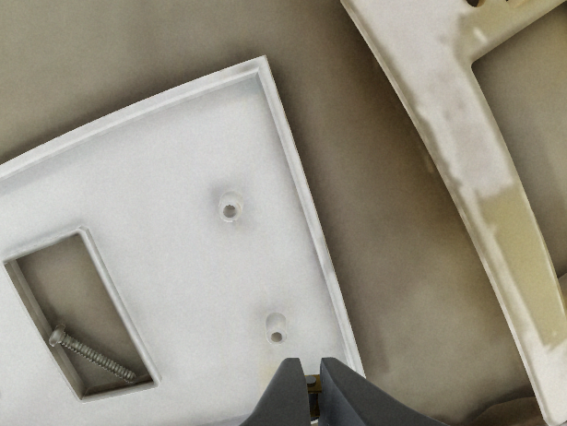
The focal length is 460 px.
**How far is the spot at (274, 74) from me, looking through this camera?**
0.091 meters, roughly.

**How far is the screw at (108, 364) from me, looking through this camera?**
0.106 meters, roughly.

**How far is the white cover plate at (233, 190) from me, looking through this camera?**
0.095 meters, roughly.

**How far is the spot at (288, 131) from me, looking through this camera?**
0.085 meters, roughly.

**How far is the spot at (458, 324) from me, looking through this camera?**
0.111 meters, roughly.

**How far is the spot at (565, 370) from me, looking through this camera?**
0.093 meters, roughly.

